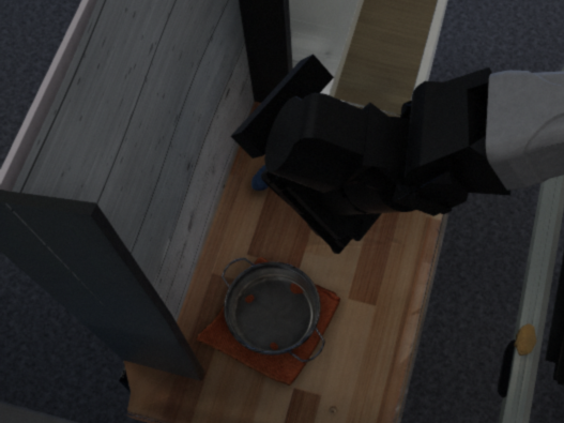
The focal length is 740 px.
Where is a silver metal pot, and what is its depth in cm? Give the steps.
Location: (243, 321)
Endpoints: (223, 305), (319, 315)
Apparent size = sqrt((319 - 223)**2 + (315 - 305)**2) = 97 px
Physical size ~ 9.8 cm
Depth = focal length * physical size / apparent size = 740 * 9.8 / 97 = 74.8 cm
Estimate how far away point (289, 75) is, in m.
0.600
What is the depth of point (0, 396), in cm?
134.3
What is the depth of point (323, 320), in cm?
78.5
